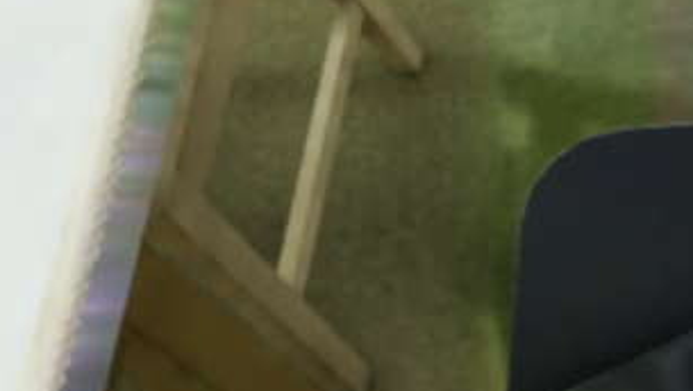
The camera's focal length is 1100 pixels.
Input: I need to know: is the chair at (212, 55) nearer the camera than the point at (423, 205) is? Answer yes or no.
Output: Yes
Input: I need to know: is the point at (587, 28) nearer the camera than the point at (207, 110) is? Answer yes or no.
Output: No
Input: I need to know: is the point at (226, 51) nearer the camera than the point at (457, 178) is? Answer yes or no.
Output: Yes
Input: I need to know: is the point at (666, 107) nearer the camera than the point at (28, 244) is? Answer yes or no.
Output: No
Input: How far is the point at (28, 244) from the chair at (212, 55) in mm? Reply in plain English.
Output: Somewhere around 543 mm.
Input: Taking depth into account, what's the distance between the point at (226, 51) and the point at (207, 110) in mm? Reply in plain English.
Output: Just about 61 mm.
